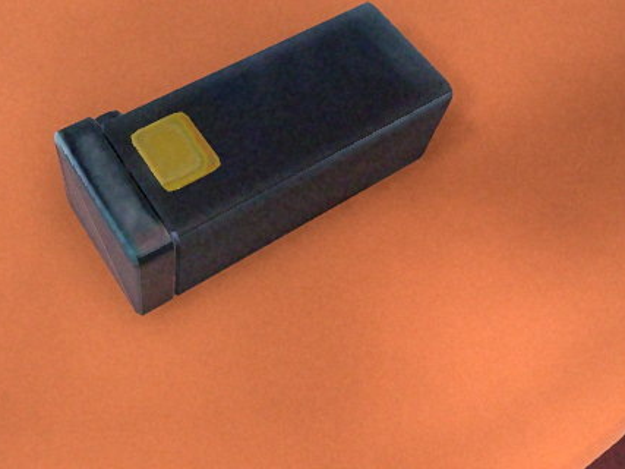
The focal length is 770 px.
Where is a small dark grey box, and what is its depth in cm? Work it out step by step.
Location: (226, 138)
Opposite edges: (86, 231), (413, 45)
Span in the image = √((413 − 86)² + (231 − 45)²) = 376 px
Physical span ≈ 7.0 cm
Distance from the camera = focal length × physical span / span in the image = 770 × 7.0 / 376 = 14.3 cm
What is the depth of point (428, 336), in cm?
14.2
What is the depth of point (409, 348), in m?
0.141
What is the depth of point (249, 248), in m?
0.143
